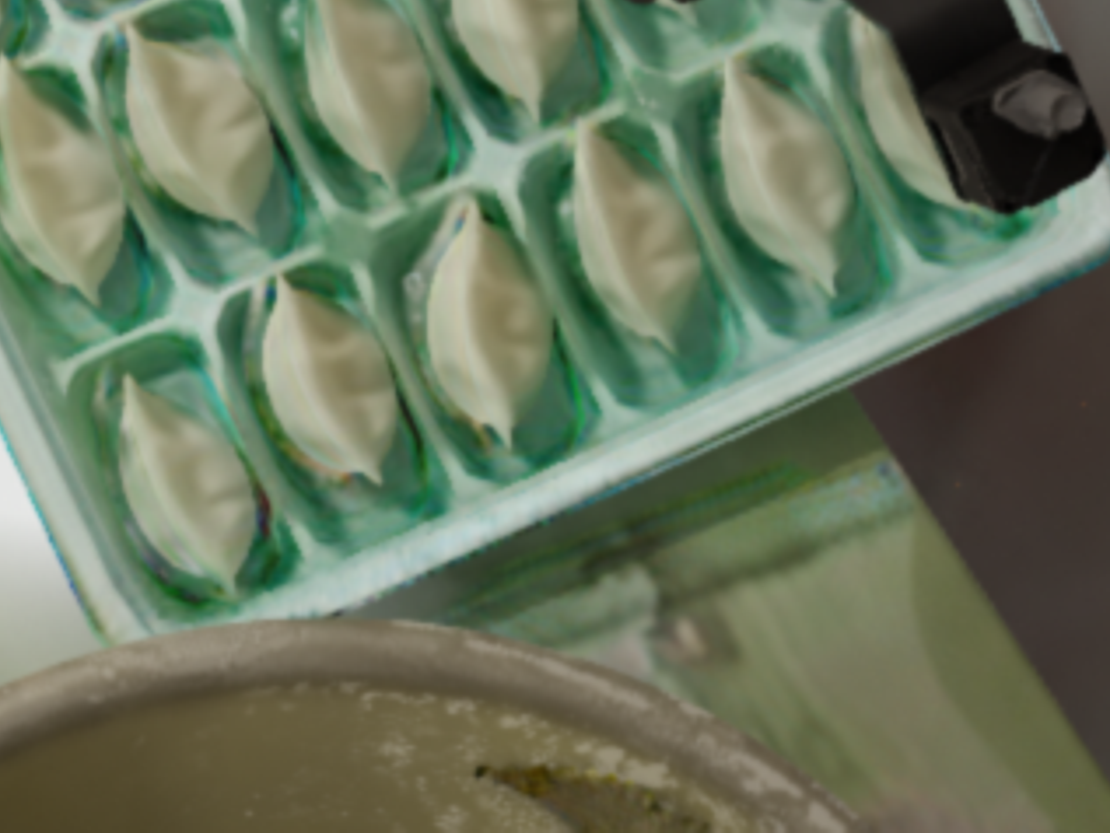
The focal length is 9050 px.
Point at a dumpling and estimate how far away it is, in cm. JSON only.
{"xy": [495, 386], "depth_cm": 189.7}
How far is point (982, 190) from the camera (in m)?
1.775
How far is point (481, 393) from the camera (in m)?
1.894
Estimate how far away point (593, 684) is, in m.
1.794
